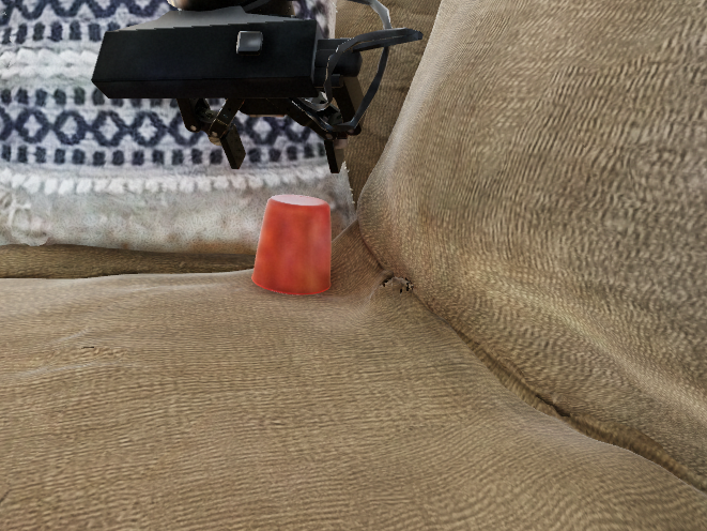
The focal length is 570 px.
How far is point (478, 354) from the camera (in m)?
0.434
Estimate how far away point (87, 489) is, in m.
0.271
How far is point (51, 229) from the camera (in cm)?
63.7
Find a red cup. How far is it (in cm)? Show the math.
Pixel: (294, 229)
Edges: (290, 294), (293, 195)
Size in the image = √((293 − 290)² + (294 − 195)²) = 99 px
Physical size ≈ 9.7 cm
Distance from the camera = focal length × physical size / size in the image = 570 × 9.7 / 99 = 55.8 cm
